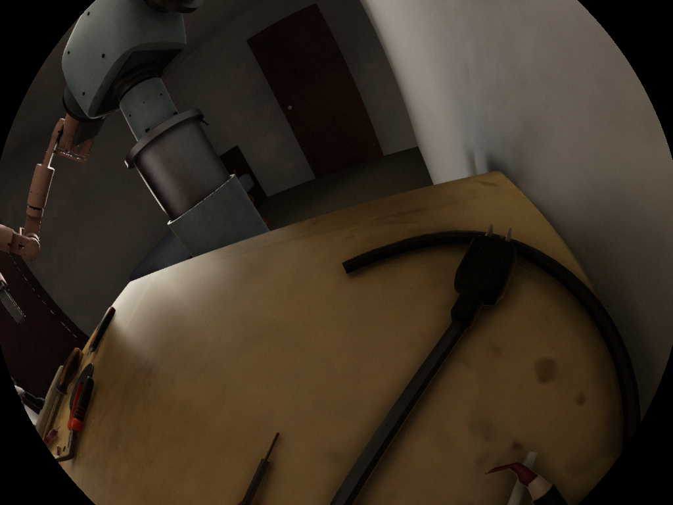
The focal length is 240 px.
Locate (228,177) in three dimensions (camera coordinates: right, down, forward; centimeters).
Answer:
(-21.3, -14.8, 42.5)

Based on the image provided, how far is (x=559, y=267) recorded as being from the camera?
0.292 feet

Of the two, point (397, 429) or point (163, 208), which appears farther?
point (163, 208)

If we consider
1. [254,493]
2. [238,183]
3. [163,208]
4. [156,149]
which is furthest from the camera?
[238,183]

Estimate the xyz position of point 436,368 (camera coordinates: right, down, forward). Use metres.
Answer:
(0.044, 0.051, 0.091)

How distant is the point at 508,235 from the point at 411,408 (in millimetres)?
103

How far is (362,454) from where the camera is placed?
0.07m

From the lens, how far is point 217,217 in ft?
1.28

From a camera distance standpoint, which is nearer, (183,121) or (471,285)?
(471,285)

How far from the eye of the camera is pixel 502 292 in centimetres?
9.7

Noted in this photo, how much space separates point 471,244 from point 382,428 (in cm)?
10.2

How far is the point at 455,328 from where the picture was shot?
0.10m

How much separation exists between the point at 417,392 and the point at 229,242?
41.2 cm

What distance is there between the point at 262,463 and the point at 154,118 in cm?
49.7

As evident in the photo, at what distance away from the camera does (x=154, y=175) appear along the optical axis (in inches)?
12.67

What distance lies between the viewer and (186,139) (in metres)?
0.33

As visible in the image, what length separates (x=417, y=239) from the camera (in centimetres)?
15.7
